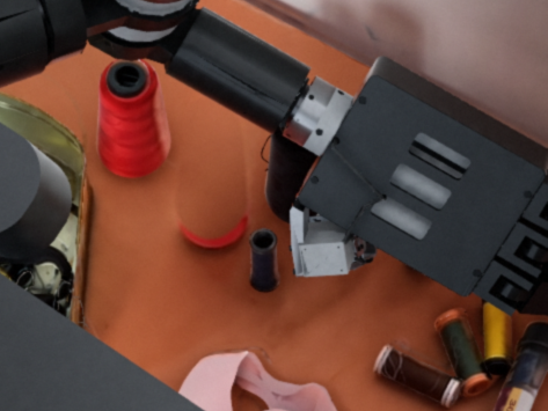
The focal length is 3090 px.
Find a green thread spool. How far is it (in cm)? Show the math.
Pixel: (455, 335)
Edge pixels: (447, 310), (479, 393)
Apparent span = √((479 - 447)² + (393 - 310)²) = 89 px
True span ≈ 6.3 cm
Distance = focal length × true span / apparent span = 3090 × 6.3 / 89 = 218.7 cm
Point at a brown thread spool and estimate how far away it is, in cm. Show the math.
Pixel: (437, 382)
Edge pixels: (377, 356), (458, 395)
Apparent span = √((458 - 377)² + (395 - 356)²) = 90 px
True span ≈ 6.1 cm
Distance = focal length × true span / apparent span = 3090 × 6.1 / 90 = 209.4 cm
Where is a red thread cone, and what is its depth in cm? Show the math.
Pixel: (121, 103)
Edge pixels: (97, 118), (166, 118)
Apparent span = 166 - 97 = 69 px
True span ≈ 5.0 cm
Distance = focal length × true span / apparent span = 3090 × 5.0 / 69 = 223.9 cm
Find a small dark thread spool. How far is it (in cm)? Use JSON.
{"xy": [267, 276], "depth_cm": 217.3}
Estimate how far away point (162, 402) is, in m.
1.317
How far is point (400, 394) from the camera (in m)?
2.137
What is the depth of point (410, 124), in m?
2.004
